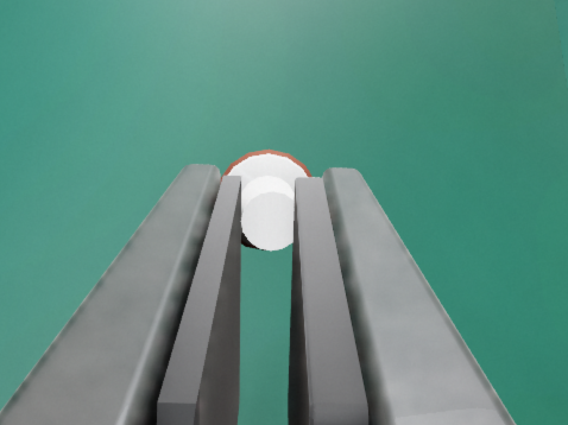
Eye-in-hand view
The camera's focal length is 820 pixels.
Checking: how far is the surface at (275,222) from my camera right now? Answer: Approximately 90 millimeters
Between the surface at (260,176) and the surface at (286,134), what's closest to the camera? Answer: The surface at (260,176)
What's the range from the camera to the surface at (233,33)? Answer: Approximately 349 millimeters
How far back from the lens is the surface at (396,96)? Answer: Approximately 341 millimeters
